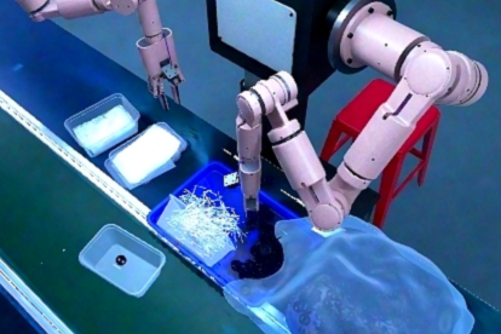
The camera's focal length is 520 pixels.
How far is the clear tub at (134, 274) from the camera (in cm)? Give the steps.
Real size ≈ 18.2 cm
Opposite edges: (92, 239), (154, 279)
Size in pixels = sqrt((154 - 92)^2 + (279 - 239)^2) = 74 px
Distance from the camera = focal length * real size / size in pixels = 520 * 18.2 / 74 = 127.9 cm
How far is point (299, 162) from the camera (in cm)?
95.1
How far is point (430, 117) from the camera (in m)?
1.83
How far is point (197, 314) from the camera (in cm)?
120.0
